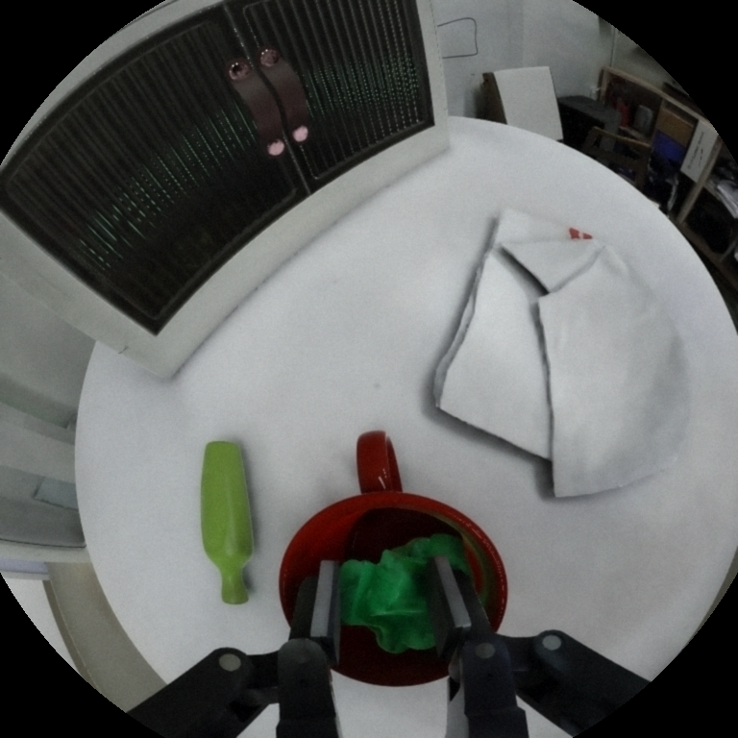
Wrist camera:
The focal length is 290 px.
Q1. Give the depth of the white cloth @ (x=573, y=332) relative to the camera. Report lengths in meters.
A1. Roughly 0.169 meters from the viewpoint.

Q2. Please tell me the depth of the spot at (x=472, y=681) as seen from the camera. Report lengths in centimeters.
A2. 3.6 centimeters.

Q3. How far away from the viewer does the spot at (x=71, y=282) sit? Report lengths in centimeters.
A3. Close to 12.5 centimeters.

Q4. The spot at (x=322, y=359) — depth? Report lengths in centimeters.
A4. The depth is 22.4 centimeters.

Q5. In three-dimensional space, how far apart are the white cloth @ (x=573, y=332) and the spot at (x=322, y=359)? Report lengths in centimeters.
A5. Best guess: 18.9 centimeters.

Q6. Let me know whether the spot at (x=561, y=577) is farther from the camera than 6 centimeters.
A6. yes

